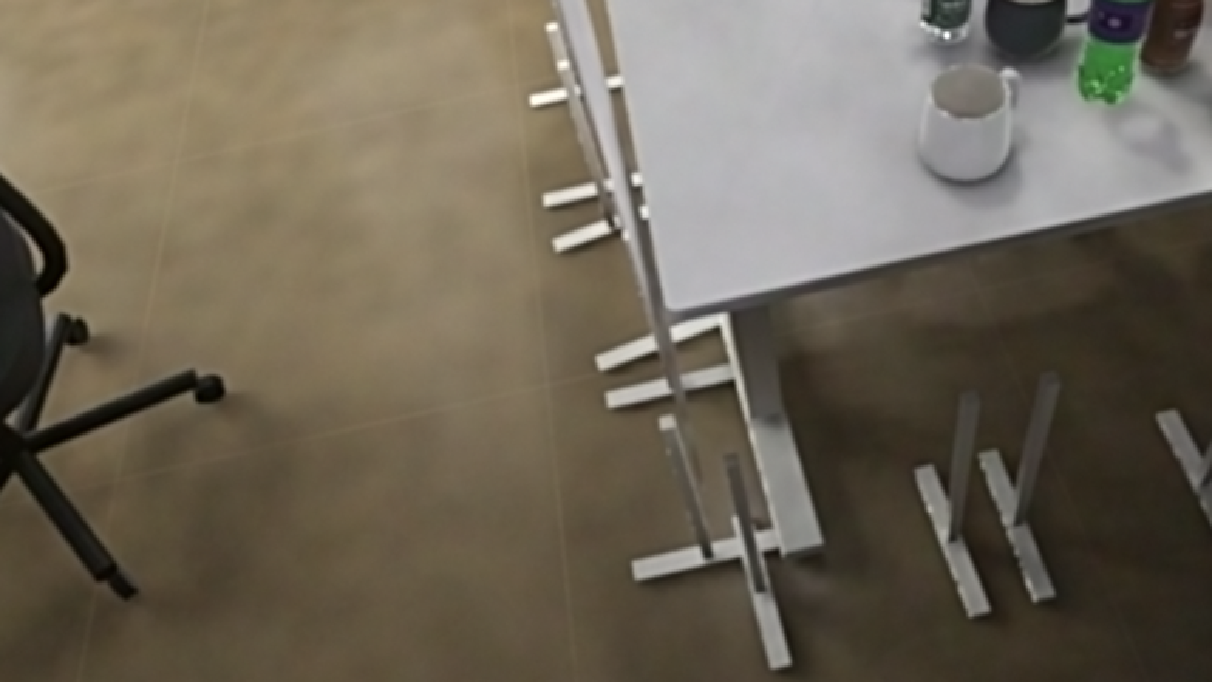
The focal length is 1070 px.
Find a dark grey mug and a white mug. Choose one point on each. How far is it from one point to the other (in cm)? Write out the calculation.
Dark grey mug: at (1025, 6), depth ≈ 119.1 cm
White mug: at (951, 107), depth ≈ 118.7 cm
Offset across the image ≈ 14.0 cm
Depth offset = 119.1 − 118.7 = 0.4 cm
Total distance = √(offset across the image² + depth offset²) = √(14.0² + 0.4²) = 14.0 cm
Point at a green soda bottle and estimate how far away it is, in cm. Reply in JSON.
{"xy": [1124, 13], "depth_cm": 108.0}
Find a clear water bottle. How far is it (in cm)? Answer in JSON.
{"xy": [940, 25], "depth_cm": 126.1}
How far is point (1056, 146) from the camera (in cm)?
116.5
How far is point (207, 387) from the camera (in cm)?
198.7
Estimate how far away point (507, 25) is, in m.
2.60
